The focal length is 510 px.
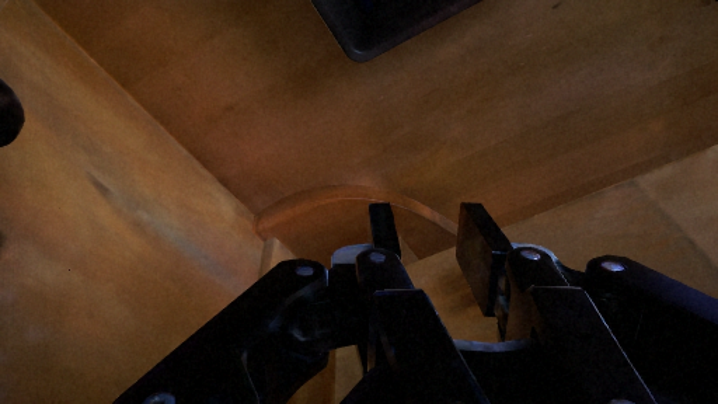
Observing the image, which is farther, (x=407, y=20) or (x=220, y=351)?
(x=407, y=20)

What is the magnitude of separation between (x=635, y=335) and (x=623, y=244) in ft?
0.348

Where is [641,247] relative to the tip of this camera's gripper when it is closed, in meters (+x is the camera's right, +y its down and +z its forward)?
(0.099, 0.010, 0.042)

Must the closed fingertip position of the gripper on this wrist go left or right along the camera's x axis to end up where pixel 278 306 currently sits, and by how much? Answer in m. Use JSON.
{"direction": "left", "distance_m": 0.039}

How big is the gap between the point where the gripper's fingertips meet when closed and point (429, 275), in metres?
0.096

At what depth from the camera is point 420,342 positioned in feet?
0.295

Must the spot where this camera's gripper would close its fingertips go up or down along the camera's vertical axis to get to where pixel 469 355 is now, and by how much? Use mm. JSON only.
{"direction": "down", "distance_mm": 20}

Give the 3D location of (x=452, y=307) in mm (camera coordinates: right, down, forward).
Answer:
(45, 51, 246)

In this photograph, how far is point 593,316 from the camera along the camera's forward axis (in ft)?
0.323

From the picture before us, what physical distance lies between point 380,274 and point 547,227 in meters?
0.154

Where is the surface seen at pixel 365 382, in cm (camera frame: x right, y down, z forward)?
(0.1, 3.4, 9.5)

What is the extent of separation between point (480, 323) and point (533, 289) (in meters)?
0.131

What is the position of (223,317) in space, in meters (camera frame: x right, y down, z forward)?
(-0.028, 0.024, 0.104)

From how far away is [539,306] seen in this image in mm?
102

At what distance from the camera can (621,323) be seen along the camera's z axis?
13.3cm

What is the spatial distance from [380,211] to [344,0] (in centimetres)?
19.6

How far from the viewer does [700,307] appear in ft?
0.356

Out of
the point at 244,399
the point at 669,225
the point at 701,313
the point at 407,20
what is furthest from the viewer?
the point at 407,20

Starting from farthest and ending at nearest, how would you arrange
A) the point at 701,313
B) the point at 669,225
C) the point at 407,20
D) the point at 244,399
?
the point at 407,20 > the point at 669,225 > the point at 701,313 > the point at 244,399

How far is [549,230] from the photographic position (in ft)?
0.806

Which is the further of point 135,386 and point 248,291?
point 248,291

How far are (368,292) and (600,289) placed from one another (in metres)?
0.058

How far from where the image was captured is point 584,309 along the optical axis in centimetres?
10.1

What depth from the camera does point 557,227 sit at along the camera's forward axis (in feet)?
0.802

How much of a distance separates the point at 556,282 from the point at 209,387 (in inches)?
3.09

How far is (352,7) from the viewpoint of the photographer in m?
0.321

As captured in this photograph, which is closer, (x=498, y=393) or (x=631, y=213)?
(x=498, y=393)
